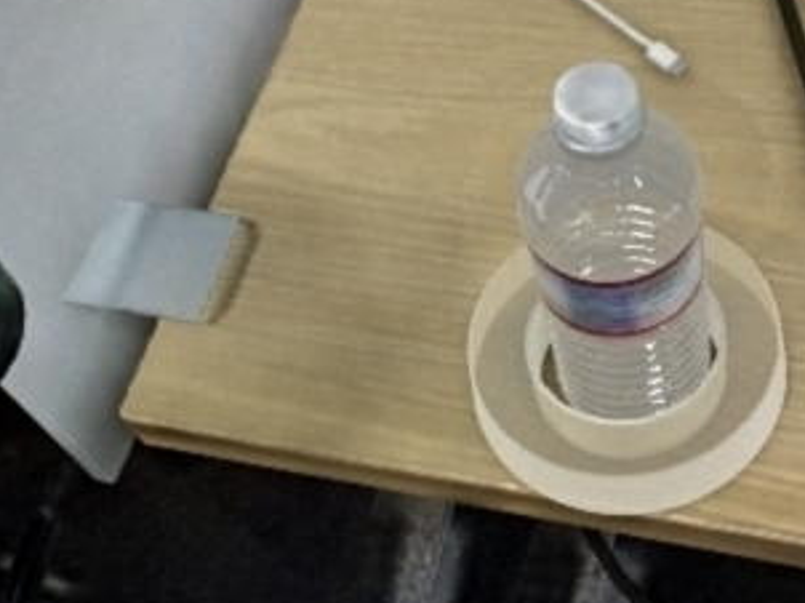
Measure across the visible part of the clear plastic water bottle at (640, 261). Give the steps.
Actual size ≈ 6.0 cm
Opposite edges: (533, 277), (703, 252)
Apparent size = √((703 - 533)² + (277 - 252)²) = 172 px
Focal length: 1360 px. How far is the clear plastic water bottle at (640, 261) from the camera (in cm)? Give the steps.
Depth = focal length · actual size / apparent size = 1360 · 6.0 / 172 = 47.4 cm
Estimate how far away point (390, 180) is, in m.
0.655
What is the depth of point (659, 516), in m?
0.554
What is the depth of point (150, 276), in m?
0.637
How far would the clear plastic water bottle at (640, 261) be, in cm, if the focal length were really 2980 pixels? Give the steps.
Depth = focal length · actual size / apparent size = 2980 · 6.0 / 172 = 104.0 cm
